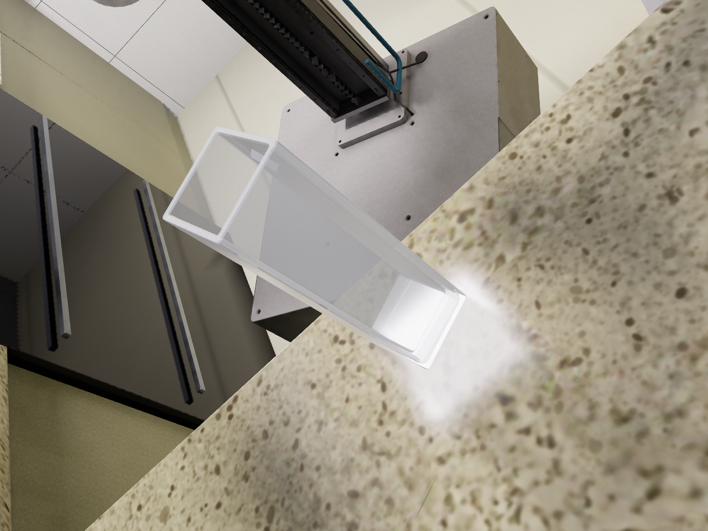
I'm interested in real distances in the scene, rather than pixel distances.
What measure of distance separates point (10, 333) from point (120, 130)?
1.22 meters

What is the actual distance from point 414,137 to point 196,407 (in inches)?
27.23

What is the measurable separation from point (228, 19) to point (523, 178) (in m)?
0.84

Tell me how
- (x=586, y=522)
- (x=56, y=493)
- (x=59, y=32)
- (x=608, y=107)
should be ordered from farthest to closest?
(x=59, y=32) → (x=56, y=493) → (x=608, y=107) → (x=586, y=522)

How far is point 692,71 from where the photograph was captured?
22.27 inches

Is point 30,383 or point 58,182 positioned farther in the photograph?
point 58,182

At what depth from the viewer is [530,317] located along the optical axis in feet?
1.84

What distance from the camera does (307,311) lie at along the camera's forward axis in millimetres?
1396

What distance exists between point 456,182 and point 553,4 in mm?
869

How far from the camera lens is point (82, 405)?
4.097 feet

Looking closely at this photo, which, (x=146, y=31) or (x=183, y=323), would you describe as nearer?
(x=183, y=323)

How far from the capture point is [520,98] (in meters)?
1.41

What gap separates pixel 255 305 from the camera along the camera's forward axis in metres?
1.48

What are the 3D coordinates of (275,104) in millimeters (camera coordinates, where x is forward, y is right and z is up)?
(2492, -267, 548)

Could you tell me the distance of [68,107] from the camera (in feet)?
6.87

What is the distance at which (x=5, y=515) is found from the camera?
0.94 meters

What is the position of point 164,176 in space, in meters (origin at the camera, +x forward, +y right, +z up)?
(2.302, -0.597, 0.282)

